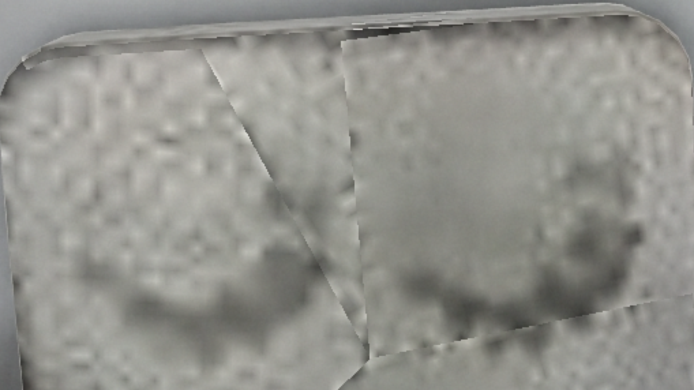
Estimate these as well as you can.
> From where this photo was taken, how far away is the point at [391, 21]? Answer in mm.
128 mm
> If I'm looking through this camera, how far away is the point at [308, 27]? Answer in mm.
127 mm
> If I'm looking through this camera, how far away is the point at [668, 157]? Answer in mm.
128 mm
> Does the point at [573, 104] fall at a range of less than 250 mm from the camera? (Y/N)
Y
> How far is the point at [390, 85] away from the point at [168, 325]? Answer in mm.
37 mm
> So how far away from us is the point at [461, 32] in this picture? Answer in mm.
125 mm
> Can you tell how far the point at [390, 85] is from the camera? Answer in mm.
127 mm
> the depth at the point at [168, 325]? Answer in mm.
135 mm
